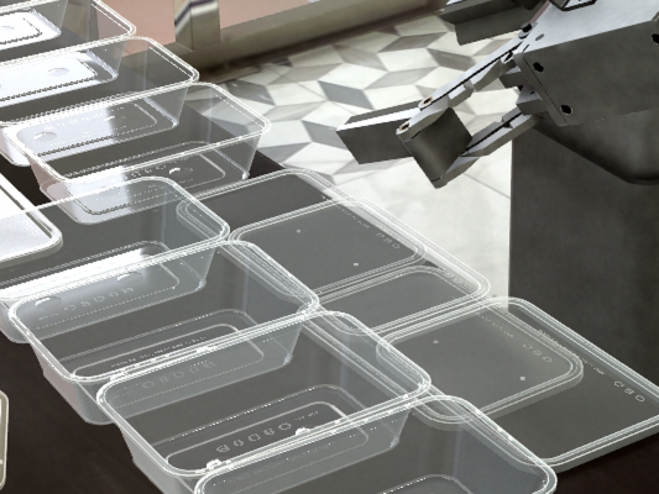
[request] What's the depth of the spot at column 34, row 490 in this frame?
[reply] 1.112 m
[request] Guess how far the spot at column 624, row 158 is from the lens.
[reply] 1.354 m
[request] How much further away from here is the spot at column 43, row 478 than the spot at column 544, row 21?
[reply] 0.282 m
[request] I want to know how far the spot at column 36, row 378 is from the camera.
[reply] 1.219 m
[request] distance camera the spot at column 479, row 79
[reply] 0.845 m
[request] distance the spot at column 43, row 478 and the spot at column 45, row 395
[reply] 0.089 m
